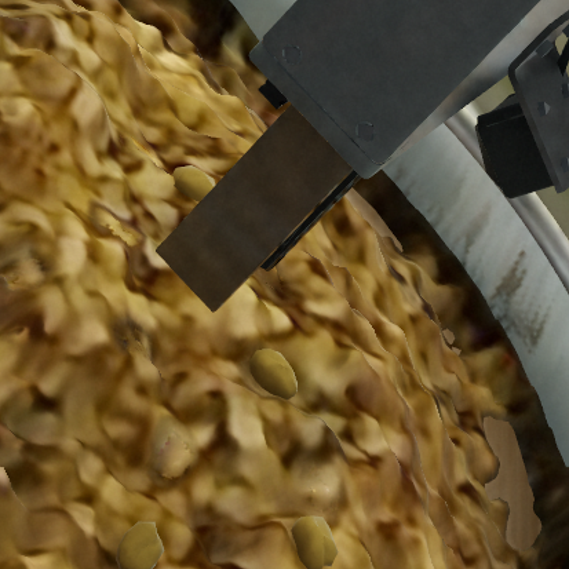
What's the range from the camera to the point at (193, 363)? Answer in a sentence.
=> The camera is 1.32 m from the point at (193, 363).
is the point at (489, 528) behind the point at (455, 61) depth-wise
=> yes
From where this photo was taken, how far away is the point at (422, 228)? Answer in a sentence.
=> I'd estimate 1.48 m.
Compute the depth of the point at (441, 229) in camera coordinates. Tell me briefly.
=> 1.48 m from the camera.
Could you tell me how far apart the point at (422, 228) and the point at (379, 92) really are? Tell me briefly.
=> ~0.32 m
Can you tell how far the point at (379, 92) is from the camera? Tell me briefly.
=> Depth: 1.16 m.
